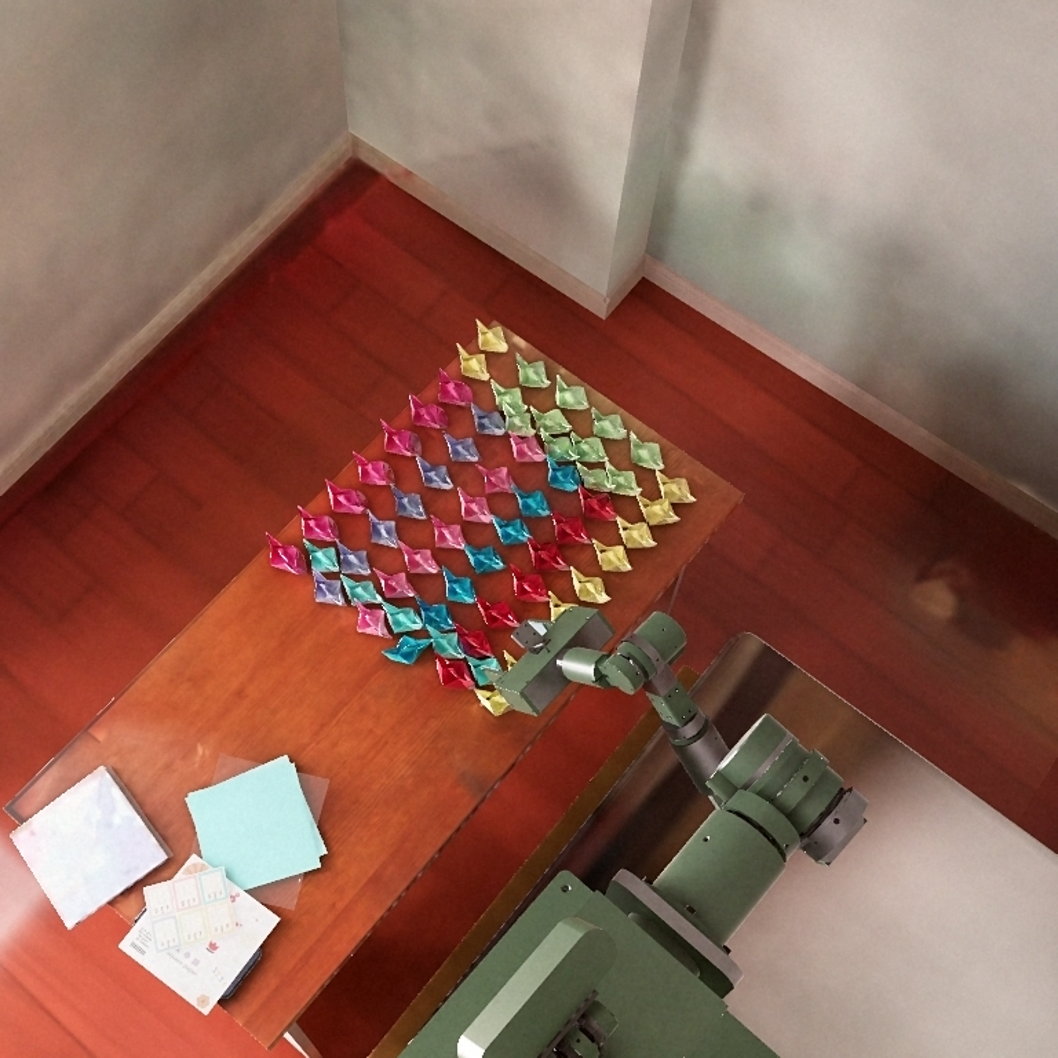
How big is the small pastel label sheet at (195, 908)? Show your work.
Physical size ≈ 10.6 cm
Opposite edges: (149, 921), (229, 899)
Apparent size = √((229 − 149)² + (921 − 899)²) = 83 px
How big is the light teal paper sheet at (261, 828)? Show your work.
Physical size ≈ 14.7 cm
Opposite edges: (199, 846), (307, 815)
Apparent size = √((307 − 199)² + (846 − 815)²) = 112 px
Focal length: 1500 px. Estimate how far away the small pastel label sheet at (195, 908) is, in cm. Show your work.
Depth = focal length × physical size / apparent size = 1500 × 10.6 / 83 = 191.6 cm
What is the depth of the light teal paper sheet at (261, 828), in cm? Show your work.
Depth = focal length × physical size / apparent size = 1500 × 14.7 / 112 = 196.9 cm
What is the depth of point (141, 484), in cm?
307.0
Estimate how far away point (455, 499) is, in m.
2.255
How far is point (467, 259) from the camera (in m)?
3.338
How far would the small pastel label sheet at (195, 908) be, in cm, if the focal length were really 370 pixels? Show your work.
Depth = focal length × physical size / apparent size = 370 × 10.6 / 83 = 47.3 cm
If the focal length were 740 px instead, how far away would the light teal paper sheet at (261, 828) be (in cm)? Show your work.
Depth = focal length × physical size / apparent size = 740 × 14.7 / 112 = 97.1 cm
